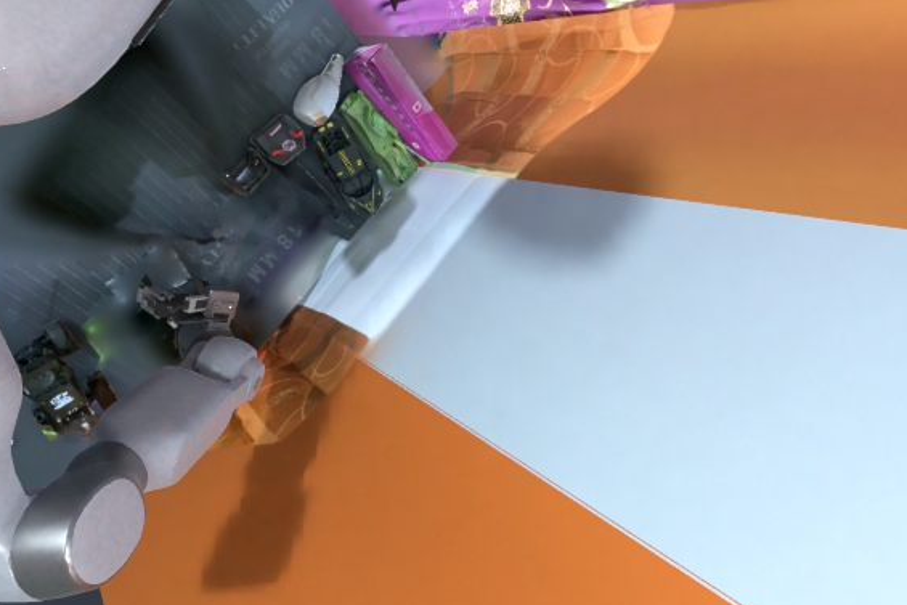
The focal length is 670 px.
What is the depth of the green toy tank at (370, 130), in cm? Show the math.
Actual span: about 20.9 cm
Endpoints: (343, 101), (411, 174)
Apparent span = sqrt((411 - 343)^2 + (174 - 101)^2) = 100 px
Depth = focal length * actual span / apparent span = 670 * 20.9 / 100 = 140.0 cm
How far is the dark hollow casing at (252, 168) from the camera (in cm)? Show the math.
Actual span: about 7.8 cm
Endpoints: (234, 189), (263, 158)
Apparent span = sqrt((263 - 234)^2 + (189 - 158)^2) = 42 px
Depth = focal length * actual span / apparent span = 670 * 7.8 / 42 = 124.4 cm
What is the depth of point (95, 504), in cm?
56.6
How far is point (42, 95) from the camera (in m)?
0.477
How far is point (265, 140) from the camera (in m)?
1.240
